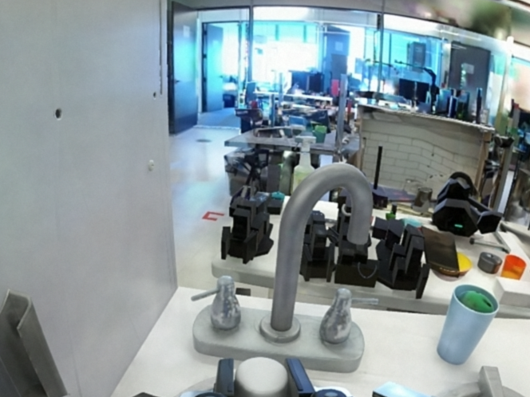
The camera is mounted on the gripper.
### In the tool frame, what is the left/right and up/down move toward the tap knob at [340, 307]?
0.078 m to the right and 0.005 m up

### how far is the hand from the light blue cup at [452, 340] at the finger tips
0.225 m

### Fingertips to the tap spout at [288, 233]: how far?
0.130 m

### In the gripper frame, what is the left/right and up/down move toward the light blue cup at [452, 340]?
0.190 m to the right and 0.031 m down

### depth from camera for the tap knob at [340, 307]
0.268 m

